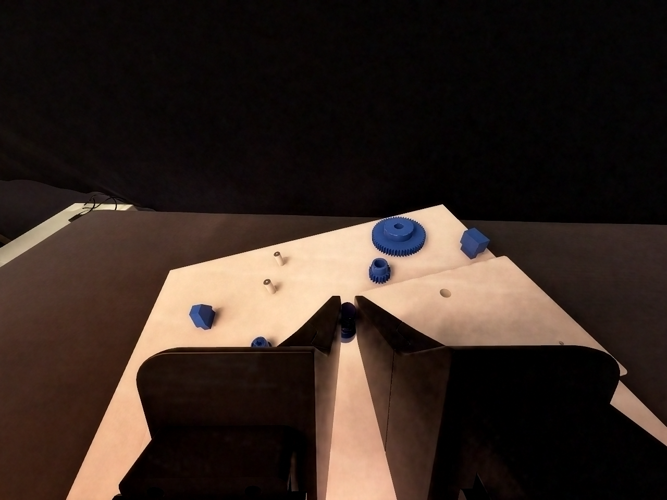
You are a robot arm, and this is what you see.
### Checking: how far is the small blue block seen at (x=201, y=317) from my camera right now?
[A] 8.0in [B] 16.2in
A

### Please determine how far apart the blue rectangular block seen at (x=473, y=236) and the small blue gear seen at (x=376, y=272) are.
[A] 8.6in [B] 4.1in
B

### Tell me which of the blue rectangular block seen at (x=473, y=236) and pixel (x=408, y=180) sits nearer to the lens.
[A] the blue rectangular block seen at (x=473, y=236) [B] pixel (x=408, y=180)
A

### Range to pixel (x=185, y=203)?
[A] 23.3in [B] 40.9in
B

